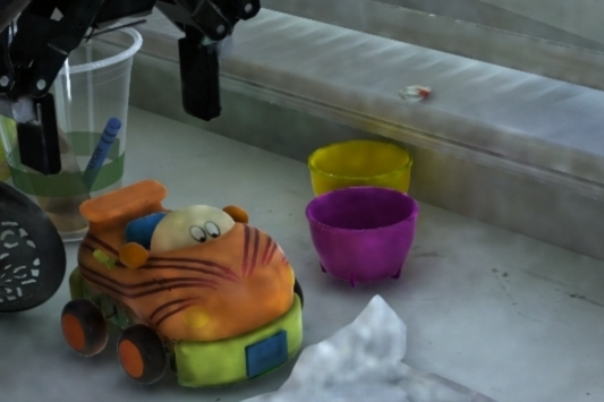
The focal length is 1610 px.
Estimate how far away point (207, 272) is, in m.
0.74
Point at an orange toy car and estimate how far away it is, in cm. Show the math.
Location: (226, 287)
Opposite edges: (74, 269), (302, 308)
Size in pixels = √((302 − 74)² + (308 − 269)²) = 231 px
Actual size ≈ 11.6 cm
Depth = focal length × actual size ÷ size in pixels = 1610 × 11.6 ÷ 231 = 80.8 cm
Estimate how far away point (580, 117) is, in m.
0.85
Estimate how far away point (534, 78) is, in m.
0.91
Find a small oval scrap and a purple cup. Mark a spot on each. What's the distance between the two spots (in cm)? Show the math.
Small oval scrap: at (417, 93), depth ≈ 88.6 cm
Purple cup: at (373, 234), depth ≈ 81.9 cm
Difference across the image ≈ 8.0 cm
Depth difference = 88.6 − 81.9 = 6.7 cm
Total distance = √(difference across the image² + depth difference²) = √(8.0² + 6.7²) = 10.4 cm
